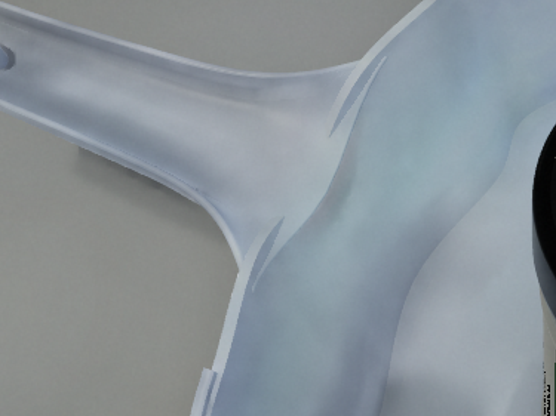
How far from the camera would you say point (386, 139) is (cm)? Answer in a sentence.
The depth is 19.1 centimetres.
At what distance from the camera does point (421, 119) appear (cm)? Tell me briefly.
Approximately 19.5 centimetres.
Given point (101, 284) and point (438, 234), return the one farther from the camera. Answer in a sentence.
My answer is point (101, 284).
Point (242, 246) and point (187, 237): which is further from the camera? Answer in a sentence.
Point (187, 237) is more distant.
